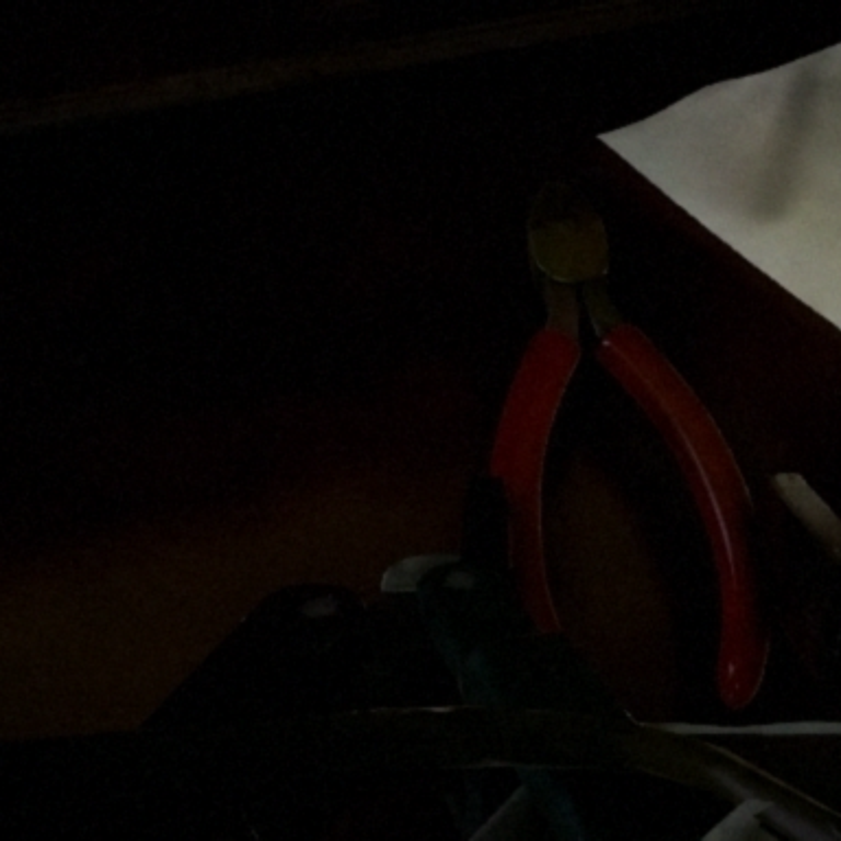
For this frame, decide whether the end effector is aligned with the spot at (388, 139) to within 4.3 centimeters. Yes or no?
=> no
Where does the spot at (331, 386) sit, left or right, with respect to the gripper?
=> left
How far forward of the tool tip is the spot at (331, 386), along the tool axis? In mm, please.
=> 49 millimeters
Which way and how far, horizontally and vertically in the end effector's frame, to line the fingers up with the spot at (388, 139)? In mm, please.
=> 52 millimeters left, 65 millimeters up
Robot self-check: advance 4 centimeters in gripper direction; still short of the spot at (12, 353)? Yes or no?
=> yes
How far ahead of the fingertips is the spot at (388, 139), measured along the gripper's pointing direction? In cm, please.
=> 11.6 centimeters
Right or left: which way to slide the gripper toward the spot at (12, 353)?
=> left
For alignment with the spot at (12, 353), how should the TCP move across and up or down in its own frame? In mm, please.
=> 138 millimeters left, 19 millimeters up
